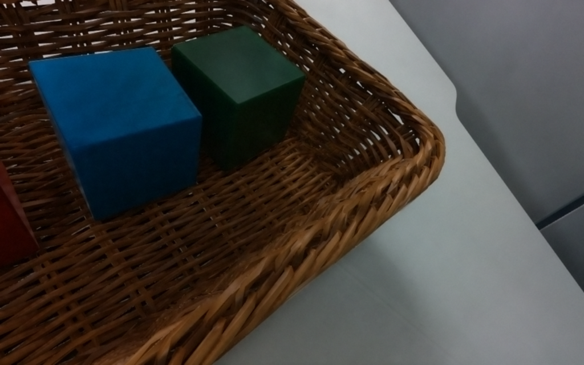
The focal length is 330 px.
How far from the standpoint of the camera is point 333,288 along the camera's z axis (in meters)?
0.179

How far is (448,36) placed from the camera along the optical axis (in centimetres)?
39.6

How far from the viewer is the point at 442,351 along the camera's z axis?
0.571 feet

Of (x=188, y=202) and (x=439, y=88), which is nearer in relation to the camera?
(x=188, y=202)

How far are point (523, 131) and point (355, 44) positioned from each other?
0.604ft

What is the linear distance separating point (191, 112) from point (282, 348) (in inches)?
4.45

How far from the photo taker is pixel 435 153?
171 mm

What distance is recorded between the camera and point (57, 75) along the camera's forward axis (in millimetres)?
129

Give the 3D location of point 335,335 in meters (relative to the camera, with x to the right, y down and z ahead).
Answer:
(0.022, 0.075, 0.164)

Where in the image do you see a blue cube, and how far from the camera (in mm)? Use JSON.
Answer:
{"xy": [137, 127], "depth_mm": 125}

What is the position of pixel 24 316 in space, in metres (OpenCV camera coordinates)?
(-0.100, 0.050, 0.125)

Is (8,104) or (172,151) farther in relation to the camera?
(8,104)

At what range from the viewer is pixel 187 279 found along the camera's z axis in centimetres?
15.0

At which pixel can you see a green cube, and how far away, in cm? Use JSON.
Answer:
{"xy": [263, 106], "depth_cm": 16.3}

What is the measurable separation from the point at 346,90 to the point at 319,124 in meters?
0.028

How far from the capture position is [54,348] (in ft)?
0.403

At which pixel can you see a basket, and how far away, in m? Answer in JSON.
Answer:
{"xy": [296, 240], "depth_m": 0.115}

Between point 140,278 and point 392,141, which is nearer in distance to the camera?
point 140,278

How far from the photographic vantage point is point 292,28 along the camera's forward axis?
0.740 feet

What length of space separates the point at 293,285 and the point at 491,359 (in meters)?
0.144
